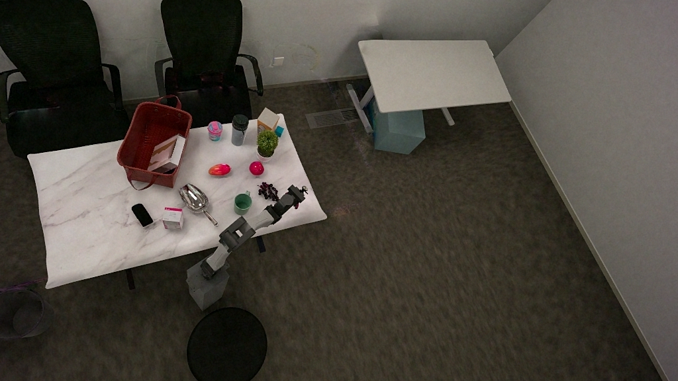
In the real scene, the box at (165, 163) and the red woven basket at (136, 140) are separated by 0.3m, point to point.
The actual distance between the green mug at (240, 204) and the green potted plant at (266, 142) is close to 0.4m.
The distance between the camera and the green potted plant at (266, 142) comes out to 2.0m.
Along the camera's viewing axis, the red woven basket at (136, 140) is 1.9m out.
